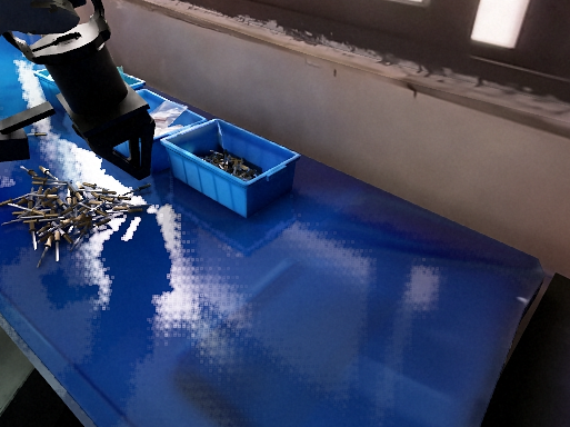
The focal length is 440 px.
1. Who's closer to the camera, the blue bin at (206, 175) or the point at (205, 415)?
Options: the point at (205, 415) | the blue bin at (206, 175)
the point at (205, 415)
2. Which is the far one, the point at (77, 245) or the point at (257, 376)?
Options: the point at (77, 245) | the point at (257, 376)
the point at (77, 245)
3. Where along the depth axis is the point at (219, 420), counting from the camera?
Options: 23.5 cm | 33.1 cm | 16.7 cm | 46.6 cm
33.1 cm
